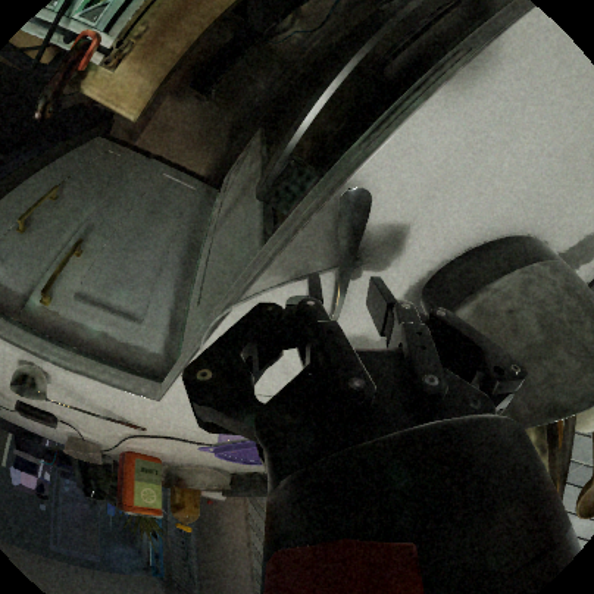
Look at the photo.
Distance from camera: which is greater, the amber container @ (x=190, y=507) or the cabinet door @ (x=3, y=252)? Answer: the amber container
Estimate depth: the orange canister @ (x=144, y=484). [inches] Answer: about 22.0 inches
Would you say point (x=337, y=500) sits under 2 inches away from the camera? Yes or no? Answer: yes
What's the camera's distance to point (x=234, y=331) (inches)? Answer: about 3.9 inches
